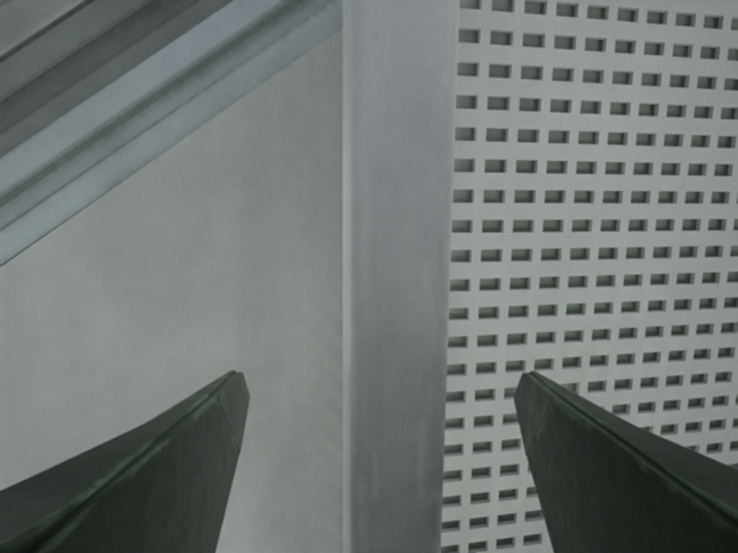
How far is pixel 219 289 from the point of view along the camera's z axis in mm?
188

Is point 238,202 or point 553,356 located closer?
point 238,202

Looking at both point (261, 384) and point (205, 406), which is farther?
point (261, 384)

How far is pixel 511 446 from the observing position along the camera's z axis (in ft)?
0.73

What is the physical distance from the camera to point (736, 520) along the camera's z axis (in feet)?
0.18

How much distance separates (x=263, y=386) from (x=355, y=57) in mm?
144

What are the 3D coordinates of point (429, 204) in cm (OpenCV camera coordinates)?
(1.0, -1.2, 8.4)

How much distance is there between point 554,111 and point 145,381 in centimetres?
18.3

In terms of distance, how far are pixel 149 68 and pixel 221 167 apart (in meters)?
0.05

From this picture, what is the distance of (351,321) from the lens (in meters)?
0.09

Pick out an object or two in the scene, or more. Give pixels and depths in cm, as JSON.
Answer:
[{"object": "white plastic basket", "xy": [387, 62], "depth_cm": 7.9}]

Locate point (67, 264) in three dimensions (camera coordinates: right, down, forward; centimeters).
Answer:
(-10.1, -0.4, 17.6)

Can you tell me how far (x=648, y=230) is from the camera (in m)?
0.21

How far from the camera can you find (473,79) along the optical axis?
0.19 metres

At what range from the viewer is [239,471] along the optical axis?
0.20m

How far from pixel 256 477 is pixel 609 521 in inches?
5.96

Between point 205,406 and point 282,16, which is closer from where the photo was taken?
point 205,406

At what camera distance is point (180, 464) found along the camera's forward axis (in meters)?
0.08
